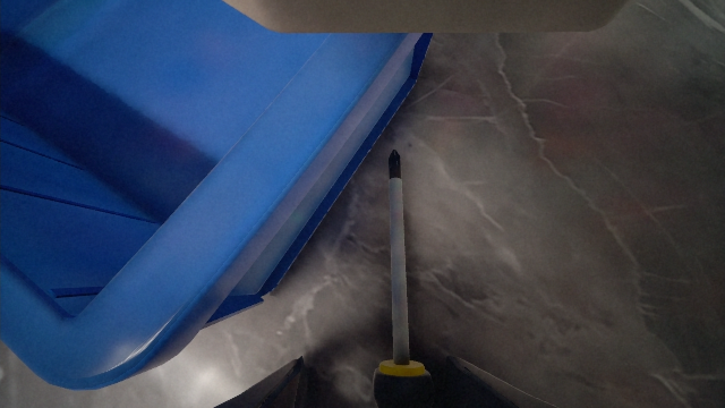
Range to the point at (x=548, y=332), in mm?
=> Approximately 89 millimetres.
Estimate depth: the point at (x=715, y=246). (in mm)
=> Approximately 95 millimetres.
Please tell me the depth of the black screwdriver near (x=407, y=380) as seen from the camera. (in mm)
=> Approximately 71 millimetres.
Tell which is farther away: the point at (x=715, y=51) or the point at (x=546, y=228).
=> The point at (x=715, y=51).
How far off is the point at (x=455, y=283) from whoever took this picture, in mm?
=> Approximately 94 millimetres.
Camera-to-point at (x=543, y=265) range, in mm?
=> Approximately 95 millimetres.
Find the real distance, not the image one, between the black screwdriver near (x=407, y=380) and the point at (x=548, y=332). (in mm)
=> Approximately 54 millimetres.
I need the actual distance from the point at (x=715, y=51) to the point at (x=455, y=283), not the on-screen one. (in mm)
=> Approximately 163 millimetres.
